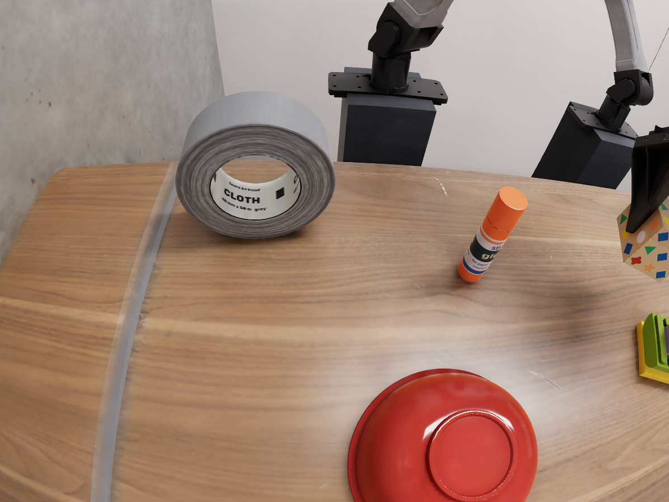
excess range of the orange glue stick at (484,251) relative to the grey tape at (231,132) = 5.0 centimeters
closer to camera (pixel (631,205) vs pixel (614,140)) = pixel (631,205)
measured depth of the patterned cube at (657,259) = 22.2 centimeters
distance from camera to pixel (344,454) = 23.5 centimeters
